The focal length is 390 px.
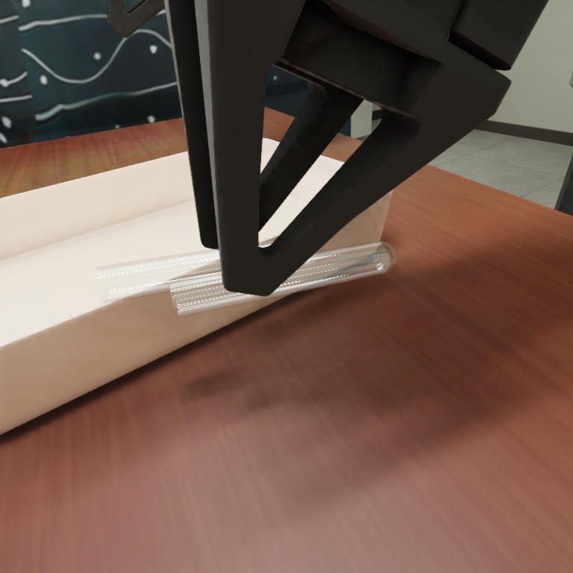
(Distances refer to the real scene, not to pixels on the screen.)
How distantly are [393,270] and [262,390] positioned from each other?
0.11 metres

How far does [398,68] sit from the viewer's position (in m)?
0.08

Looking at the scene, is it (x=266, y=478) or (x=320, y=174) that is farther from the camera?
(x=320, y=174)

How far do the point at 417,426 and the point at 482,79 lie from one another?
0.382ft

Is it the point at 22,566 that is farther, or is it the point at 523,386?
the point at 523,386

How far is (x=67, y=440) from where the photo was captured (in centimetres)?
15.3

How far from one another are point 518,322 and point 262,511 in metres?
0.15

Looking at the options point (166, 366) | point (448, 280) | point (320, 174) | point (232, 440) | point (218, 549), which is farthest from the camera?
point (320, 174)

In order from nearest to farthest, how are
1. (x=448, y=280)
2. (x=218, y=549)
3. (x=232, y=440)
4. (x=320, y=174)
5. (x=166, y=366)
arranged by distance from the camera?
1. (x=218, y=549)
2. (x=232, y=440)
3. (x=166, y=366)
4. (x=448, y=280)
5. (x=320, y=174)

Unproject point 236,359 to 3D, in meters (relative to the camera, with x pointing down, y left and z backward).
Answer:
(0.034, 0.023, -0.182)

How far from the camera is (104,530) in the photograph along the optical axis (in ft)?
0.41

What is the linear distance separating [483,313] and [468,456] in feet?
0.27

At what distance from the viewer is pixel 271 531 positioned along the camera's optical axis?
12.0 centimetres

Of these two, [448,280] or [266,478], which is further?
[448,280]

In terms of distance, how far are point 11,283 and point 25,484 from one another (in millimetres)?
154

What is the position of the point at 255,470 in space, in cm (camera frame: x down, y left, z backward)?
(6.5, 1.1, -13.6)

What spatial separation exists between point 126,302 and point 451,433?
0.13 meters

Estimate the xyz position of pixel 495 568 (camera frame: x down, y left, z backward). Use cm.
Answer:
(7.8, -5.8, -10.8)

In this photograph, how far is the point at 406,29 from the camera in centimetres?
6.9

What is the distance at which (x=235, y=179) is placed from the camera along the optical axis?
0.09 metres

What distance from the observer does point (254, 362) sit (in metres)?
0.18

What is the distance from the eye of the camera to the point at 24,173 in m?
0.47

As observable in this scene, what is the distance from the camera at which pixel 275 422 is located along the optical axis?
15.2 cm
